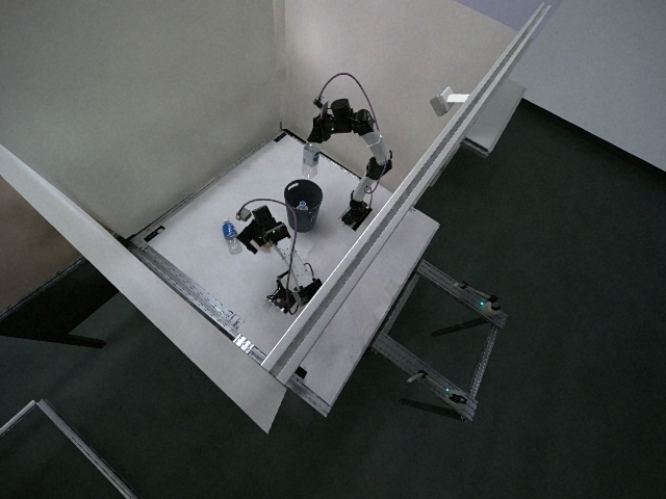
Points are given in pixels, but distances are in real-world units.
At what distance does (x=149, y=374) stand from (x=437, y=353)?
2062 mm

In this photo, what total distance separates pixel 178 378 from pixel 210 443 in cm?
45.0

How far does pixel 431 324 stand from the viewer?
209.5 centimetres

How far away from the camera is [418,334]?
2046 millimetres

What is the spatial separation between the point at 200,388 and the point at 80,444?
58.6 centimetres

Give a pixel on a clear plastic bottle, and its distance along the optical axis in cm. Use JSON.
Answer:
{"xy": [310, 167], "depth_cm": 118.6}

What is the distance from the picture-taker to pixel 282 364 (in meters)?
0.242

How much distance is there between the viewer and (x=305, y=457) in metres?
1.601

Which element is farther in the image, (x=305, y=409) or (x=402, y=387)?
(x=402, y=387)

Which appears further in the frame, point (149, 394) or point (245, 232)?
point (149, 394)

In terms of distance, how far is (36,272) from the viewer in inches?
43.57

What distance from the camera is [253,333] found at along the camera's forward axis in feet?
3.824

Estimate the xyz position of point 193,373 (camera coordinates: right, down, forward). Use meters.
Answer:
(-0.945, 0.840, 1.714)

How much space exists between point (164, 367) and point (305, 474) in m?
1.139

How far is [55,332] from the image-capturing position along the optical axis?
133.8cm

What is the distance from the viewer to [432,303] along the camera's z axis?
2.181 meters

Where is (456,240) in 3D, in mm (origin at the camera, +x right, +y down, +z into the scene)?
(1218, -87, 2506)
